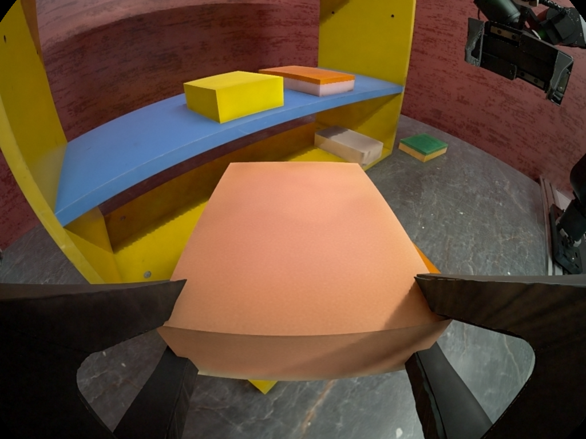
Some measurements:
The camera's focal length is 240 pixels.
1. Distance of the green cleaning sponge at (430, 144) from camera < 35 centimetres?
No
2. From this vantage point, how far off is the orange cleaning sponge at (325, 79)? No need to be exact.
24 centimetres
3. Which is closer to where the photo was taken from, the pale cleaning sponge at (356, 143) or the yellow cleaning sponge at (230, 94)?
The yellow cleaning sponge
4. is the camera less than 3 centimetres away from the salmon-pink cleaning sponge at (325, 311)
No
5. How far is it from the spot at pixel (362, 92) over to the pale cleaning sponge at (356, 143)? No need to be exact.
12 centimetres
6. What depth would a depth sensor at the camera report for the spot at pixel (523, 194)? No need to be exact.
37 centimetres
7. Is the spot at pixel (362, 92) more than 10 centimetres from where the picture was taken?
Yes
